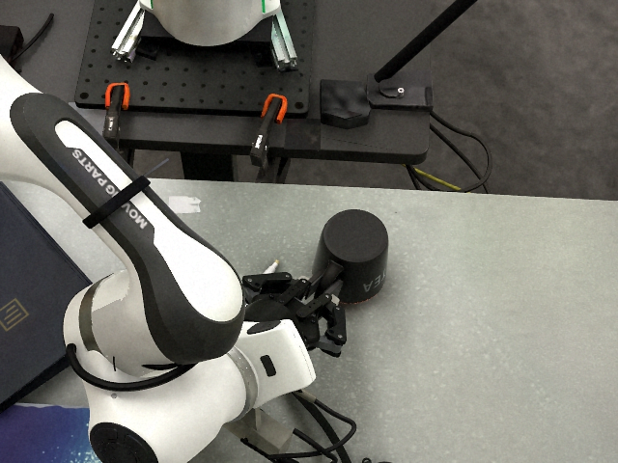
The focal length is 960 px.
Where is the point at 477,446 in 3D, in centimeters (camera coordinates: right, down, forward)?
(18.5, 23.6, 105.3)

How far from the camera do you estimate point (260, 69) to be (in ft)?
4.13

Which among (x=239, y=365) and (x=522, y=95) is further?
(x=522, y=95)

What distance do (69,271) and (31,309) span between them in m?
0.06

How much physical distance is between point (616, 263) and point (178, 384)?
1.963ft

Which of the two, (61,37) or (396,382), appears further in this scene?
(61,37)

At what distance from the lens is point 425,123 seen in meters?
1.24

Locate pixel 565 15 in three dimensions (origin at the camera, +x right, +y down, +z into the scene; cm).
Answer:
(62.0, -52.2, 232.1)

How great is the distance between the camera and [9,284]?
1.09m

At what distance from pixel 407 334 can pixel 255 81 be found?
389mm

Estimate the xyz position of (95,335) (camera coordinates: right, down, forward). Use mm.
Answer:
(-181, 88, 809)

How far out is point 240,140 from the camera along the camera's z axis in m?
1.22

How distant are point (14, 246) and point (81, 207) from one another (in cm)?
39.3

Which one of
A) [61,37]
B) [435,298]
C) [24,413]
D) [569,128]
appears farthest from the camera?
[569,128]

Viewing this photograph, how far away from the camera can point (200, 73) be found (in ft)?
4.12

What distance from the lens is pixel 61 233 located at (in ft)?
3.85

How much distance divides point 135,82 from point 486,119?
1.12 m

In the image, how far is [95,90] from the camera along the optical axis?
1.24 meters

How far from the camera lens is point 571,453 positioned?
3.447ft

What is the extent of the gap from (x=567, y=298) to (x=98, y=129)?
61.8cm

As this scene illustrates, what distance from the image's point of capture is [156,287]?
2.478 ft

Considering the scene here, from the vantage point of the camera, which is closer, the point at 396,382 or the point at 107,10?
the point at 396,382

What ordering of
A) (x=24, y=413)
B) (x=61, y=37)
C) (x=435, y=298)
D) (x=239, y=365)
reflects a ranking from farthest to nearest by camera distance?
1. (x=61, y=37)
2. (x=435, y=298)
3. (x=24, y=413)
4. (x=239, y=365)
